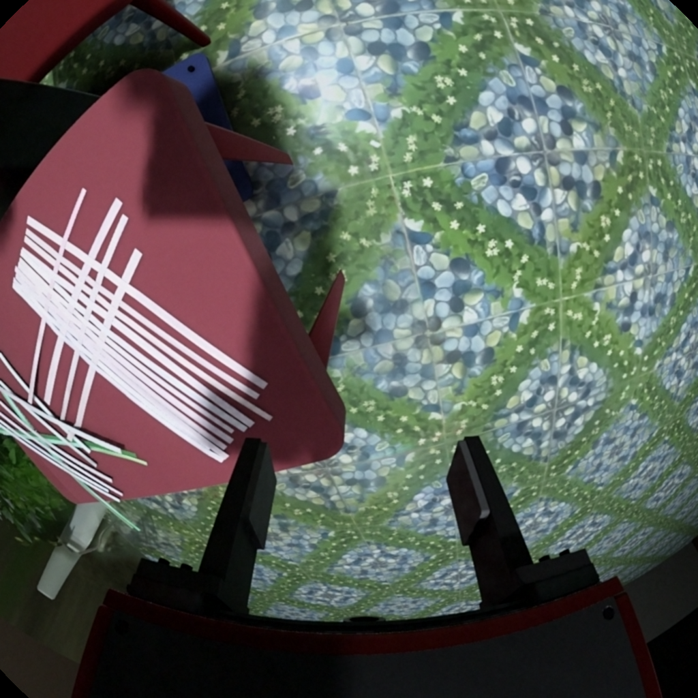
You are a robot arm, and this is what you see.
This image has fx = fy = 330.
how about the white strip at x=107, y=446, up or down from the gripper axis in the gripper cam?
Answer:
To point right at the white strip at x=107, y=446, the image-frame shift for the gripper is down.
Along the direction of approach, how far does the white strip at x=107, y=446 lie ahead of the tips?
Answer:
Moving straight along its axis, the tool tip reaches the level of the white strip at x=107, y=446 after 14.0 cm.
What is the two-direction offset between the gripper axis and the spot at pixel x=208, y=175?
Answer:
For a straight-on approach to the spot at pixel x=208, y=175, shift the end effector 11.8 cm to the left and 12.0 cm up.
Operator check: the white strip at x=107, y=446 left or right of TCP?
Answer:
Compared with the jaws, the white strip at x=107, y=446 is off to the left.
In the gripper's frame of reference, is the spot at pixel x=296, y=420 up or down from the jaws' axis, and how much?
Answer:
For the arm to point straight at the spot at pixel x=296, y=420, its up/down shift in the end effector's frame is 11.4 cm down.
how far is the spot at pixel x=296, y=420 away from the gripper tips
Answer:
Distance from the fingertips to the spot at pixel x=296, y=420: 20.0 cm.
